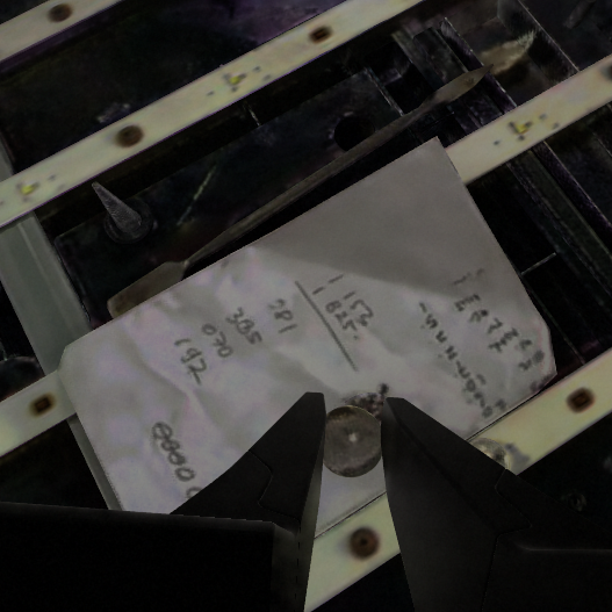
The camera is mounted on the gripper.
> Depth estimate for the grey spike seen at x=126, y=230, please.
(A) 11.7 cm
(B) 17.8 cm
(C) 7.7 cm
(B) 17.8 cm
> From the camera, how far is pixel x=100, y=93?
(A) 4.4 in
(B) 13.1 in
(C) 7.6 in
(C) 7.6 in
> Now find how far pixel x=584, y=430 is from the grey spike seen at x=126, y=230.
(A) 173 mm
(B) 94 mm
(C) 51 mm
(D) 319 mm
(A) 173 mm
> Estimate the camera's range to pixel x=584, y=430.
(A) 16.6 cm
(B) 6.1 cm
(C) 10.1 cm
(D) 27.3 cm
(A) 16.6 cm
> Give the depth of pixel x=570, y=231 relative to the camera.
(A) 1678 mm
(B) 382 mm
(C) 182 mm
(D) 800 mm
(C) 182 mm
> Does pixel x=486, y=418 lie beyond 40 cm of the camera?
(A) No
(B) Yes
(A) No
